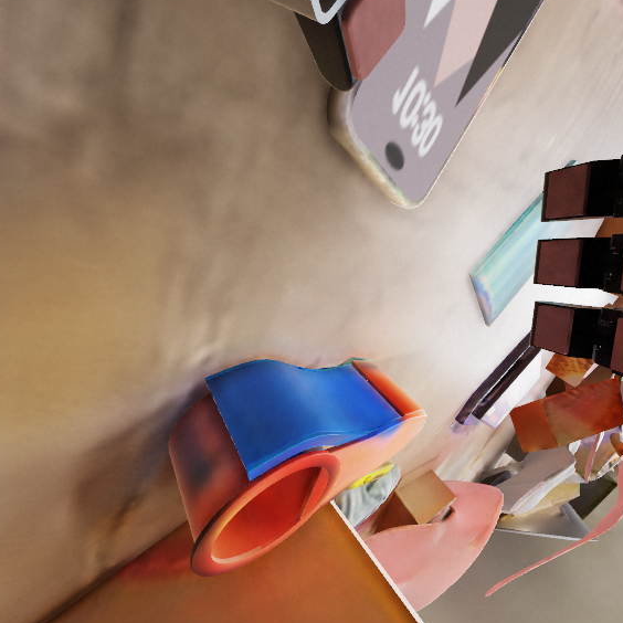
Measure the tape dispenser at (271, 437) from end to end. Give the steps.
Physical size ≈ 15.2 cm
Endpoints: (184, 505), (372, 360)
Size in the image = √((372 − 184)² + (505 − 360)²) = 237 px
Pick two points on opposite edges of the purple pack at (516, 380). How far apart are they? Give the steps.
Physical size ≈ 15.3 cm
Endpoints: (482, 421), (541, 353)
Size in the image = √((541 − 482)² + (421 − 353)²) = 90 px
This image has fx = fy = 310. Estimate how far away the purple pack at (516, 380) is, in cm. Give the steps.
Depth = focal length × physical size / size in the image = 310 × 15.3 / 90 = 52.7 cm
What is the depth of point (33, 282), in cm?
10.6
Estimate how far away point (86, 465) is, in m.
0.155
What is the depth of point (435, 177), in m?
0.175
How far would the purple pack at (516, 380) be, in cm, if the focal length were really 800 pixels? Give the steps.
Depth = focal length × physical size / size in the image = 800 × 15.3 / 90 = 136.0 cm
